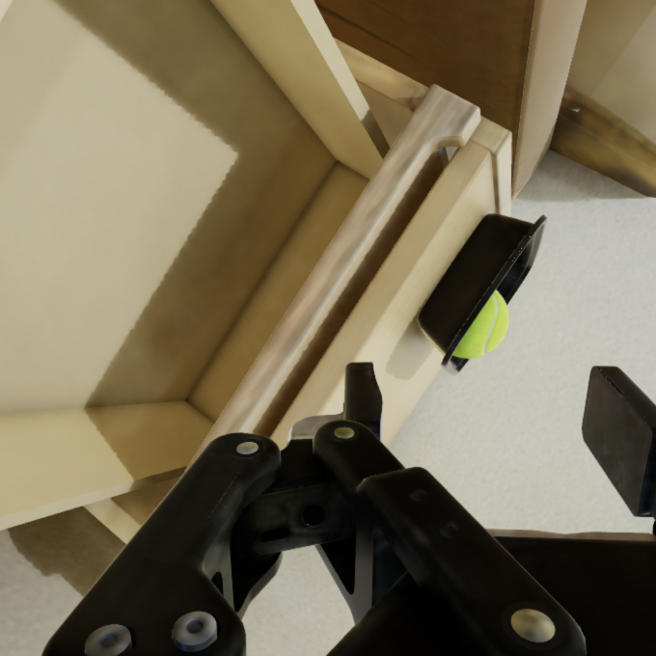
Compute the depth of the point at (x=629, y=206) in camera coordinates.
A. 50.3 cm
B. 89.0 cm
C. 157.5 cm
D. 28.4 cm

B

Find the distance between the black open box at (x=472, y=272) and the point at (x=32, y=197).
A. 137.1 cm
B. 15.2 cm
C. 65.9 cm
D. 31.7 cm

D

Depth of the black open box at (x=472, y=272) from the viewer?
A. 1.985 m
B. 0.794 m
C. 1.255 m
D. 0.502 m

D

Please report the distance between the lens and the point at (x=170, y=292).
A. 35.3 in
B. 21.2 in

B

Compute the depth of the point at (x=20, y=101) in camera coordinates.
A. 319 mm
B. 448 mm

A

